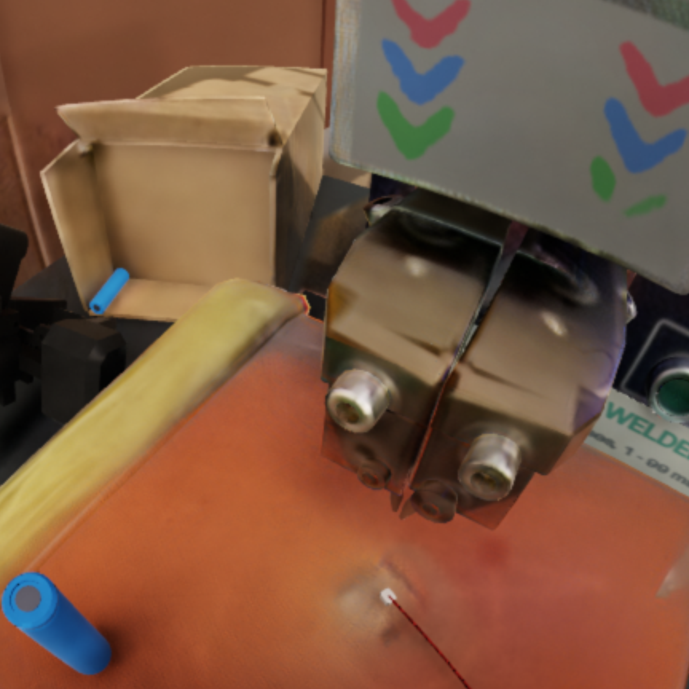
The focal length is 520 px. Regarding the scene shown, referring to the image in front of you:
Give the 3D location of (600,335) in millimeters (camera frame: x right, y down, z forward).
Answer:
(51, -2, 96)

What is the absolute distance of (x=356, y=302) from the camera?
9.4cm

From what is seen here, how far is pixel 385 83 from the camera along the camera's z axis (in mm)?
80

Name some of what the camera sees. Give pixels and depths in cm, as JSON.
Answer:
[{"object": "spot welder electrodes", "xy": [439, 401], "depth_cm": 8.4}]

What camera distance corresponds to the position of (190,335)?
226mm

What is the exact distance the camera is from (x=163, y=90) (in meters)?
0.44

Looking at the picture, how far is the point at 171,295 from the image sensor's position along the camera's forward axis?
42.1 cm

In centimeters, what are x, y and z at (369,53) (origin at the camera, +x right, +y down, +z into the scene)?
(0.6, -4.9, 7.8)

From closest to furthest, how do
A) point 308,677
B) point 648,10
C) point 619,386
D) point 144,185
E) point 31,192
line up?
point 648,10 < point 308,677 < point 619,386 < point 144,185 < point 31,192

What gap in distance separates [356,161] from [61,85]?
694 millimetres

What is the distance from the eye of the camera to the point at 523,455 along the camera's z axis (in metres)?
0.08

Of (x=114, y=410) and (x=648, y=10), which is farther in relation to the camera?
(x=114, y=410)

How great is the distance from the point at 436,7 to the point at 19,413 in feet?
1.19

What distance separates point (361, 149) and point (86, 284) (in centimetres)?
36.5

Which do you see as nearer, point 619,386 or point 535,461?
point 535,461

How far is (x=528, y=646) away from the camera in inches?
5.62

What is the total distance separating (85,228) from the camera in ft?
1.21

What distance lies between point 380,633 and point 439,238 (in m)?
0.12
